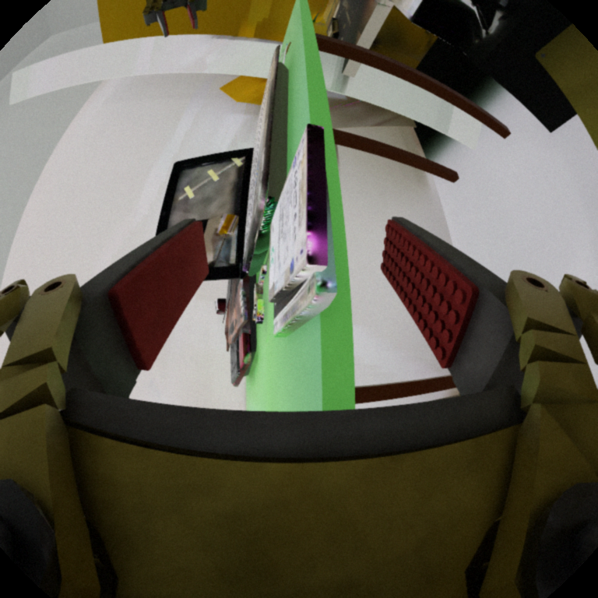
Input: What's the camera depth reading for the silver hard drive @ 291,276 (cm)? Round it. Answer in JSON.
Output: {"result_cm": 12}
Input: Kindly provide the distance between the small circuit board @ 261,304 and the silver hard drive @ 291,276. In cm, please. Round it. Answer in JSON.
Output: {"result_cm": 20}
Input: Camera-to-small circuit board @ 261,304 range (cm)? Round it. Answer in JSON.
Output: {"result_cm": 31}
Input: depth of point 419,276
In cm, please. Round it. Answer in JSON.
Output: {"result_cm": 7}
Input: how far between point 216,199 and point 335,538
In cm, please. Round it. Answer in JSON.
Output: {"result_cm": 47}
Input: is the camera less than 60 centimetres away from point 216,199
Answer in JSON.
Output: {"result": true}
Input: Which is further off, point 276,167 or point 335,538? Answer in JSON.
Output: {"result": "point 276,167"}
